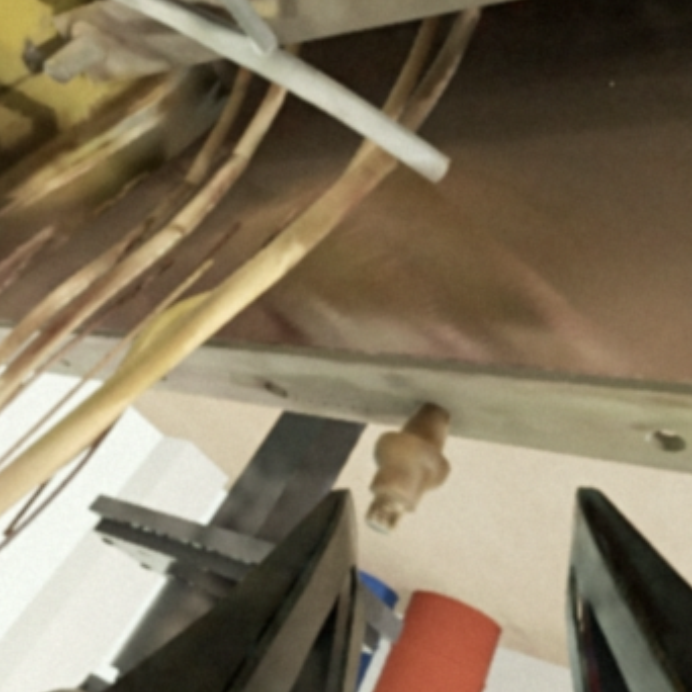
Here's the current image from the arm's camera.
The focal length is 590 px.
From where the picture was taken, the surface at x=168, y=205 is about 0.36m away.
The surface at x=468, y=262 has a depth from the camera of 0.21m.
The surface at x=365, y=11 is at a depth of 0.26m.
